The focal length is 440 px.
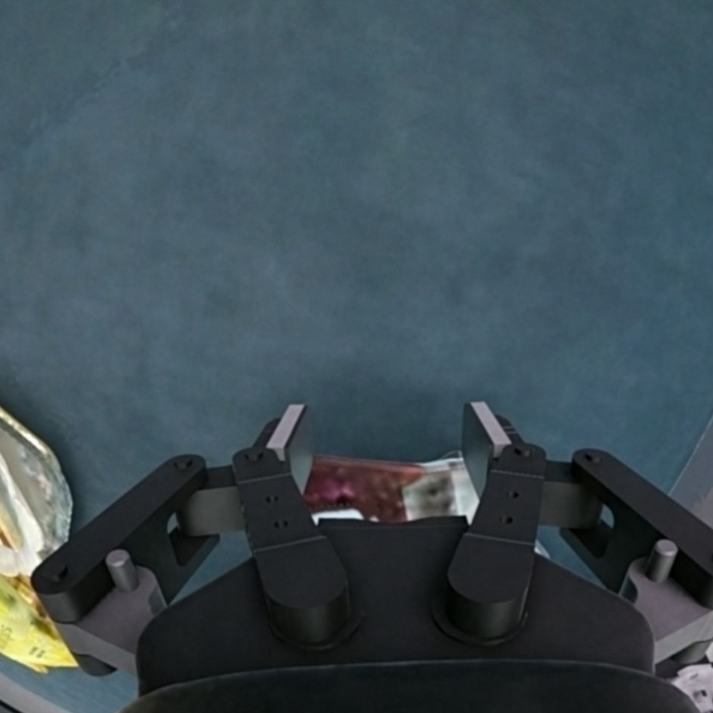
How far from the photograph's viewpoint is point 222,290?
17.5 centimetres

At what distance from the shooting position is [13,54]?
0.440 ft

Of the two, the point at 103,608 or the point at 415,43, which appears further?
the point at 415,43

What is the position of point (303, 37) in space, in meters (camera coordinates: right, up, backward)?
(-0.022, 0.120, -0.135)

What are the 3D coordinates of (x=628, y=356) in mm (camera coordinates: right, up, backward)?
(123, 0, -173)

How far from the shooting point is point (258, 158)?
154mm

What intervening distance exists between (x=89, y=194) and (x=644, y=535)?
227 millimetres

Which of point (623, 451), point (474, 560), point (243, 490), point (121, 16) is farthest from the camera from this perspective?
point (623, 451)

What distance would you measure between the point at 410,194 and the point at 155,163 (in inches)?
4.11

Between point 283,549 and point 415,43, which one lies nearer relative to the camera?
point 283,549

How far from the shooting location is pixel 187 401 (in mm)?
196

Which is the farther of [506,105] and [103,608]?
[506,105]

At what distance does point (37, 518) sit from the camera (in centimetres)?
24.3

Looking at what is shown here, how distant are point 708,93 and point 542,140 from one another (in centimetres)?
9.1

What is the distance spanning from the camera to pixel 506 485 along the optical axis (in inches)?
3.28

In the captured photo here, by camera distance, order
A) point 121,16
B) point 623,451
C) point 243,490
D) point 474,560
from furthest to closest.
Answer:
point 623,451 → point 121,16 → point 243,490 → point 474,560

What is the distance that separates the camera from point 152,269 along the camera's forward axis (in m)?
0.173

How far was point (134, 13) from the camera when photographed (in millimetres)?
130

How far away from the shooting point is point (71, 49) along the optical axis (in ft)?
0.445

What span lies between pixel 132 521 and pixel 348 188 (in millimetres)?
131

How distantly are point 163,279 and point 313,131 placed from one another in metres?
0.087

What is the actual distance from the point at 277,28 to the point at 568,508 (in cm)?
18.9

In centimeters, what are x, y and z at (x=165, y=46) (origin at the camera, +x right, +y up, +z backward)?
(-8.0, 12.6, -13.7)
